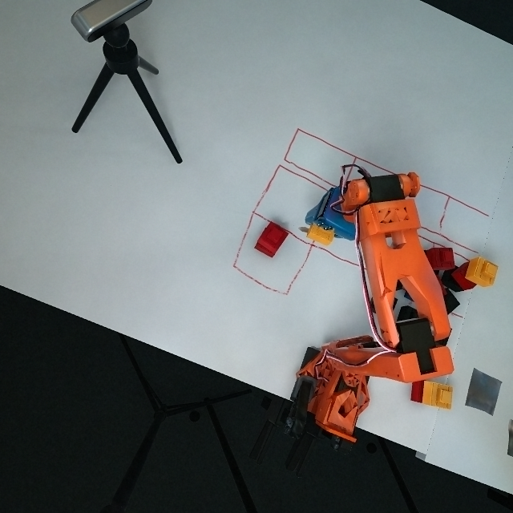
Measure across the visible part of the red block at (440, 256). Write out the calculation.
Actual span: about 3.4 cm
Edge pixels: (440, 247), (440, 270)
Span in pixels = 270 - 247 = 23 px
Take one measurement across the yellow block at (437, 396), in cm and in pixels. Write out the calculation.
Actual span: about 3.1 cm
Edge pixels: (435, 406), (440, 384)
Span in pixels = sqrt((440 - 435)^2 + (406 - 384)^2) = 23 px
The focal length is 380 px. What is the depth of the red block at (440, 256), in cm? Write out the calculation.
Depth = focal length * actual span / span in pixels = 380 * 3.4 / 23 = 56.2 cm
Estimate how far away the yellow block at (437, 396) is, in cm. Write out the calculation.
Depth = focal length * actual span / span in pixels = 380 * 3.1 / 23 = 51.2 cm
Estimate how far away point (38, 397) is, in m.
1.161
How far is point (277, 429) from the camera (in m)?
1.251
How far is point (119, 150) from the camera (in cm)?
59.2
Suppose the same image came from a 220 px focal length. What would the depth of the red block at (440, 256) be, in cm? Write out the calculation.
Depth = focal length * actual span / span in pixels = 220 * 3.4 / 23 = 32.5 cm
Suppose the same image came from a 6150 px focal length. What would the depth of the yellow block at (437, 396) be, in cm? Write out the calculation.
Depth = focal length * actual span / span in pixels = 6150 * 3.1 / 23 = 828.9 cm
